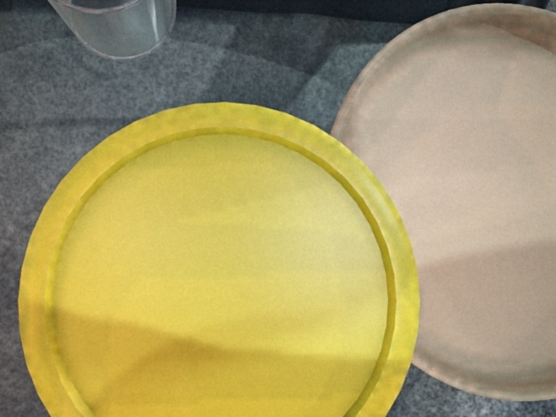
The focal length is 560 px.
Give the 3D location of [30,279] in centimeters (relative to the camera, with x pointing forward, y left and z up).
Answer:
(8.9, 4.1, -1.2)

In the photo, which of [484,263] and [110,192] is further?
[484,263]

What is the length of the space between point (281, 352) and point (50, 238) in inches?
1.70

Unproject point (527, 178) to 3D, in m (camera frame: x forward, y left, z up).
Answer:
(0.309, -0.134, 0.016)

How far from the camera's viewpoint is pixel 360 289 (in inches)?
3.83

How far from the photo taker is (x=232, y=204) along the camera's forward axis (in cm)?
9.6

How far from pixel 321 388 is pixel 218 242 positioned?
0.100 ft

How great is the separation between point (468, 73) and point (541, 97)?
0.04 m

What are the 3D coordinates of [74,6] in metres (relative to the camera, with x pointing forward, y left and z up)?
(0.219, 0.081, 0.081)

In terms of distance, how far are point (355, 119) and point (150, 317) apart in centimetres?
22.4

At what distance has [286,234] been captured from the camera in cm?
9.6

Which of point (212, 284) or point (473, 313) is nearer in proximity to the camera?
point (212, 284)

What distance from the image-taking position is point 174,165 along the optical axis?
9.5cm

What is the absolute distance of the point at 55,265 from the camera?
91 millimetres

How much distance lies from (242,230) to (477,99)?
249 millimetres

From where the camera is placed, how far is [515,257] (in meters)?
0.30

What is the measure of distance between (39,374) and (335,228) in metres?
0.06

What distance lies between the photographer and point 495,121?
1.012ft

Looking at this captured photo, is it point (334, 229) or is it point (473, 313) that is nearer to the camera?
point (334, 229)

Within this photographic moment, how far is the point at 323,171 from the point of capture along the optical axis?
0.321ft

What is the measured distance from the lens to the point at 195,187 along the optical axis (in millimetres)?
95
